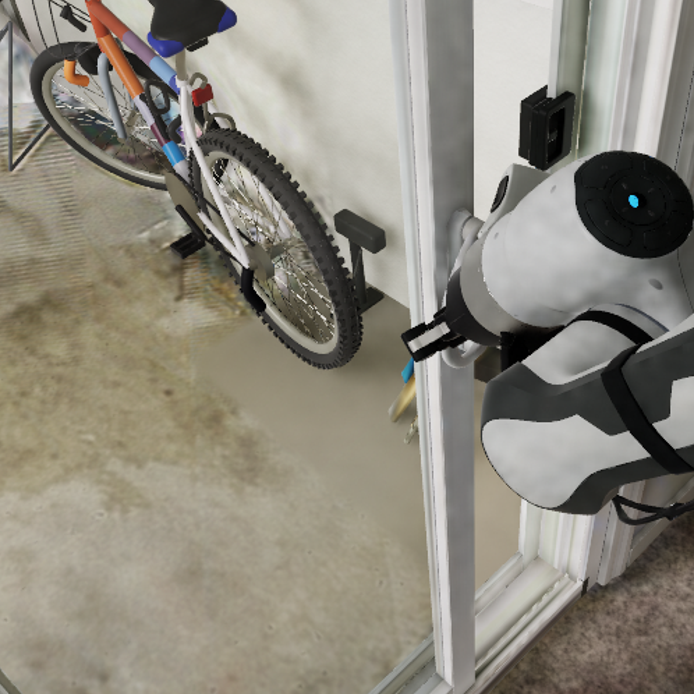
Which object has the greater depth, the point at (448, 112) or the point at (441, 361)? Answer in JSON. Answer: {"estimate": "point at (441, 361)"}
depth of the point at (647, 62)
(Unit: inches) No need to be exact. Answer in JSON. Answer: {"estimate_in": 37}
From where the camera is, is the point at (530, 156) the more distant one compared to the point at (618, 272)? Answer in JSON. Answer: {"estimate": true}
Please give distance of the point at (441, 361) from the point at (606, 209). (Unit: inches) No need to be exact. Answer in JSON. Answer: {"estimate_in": 17}
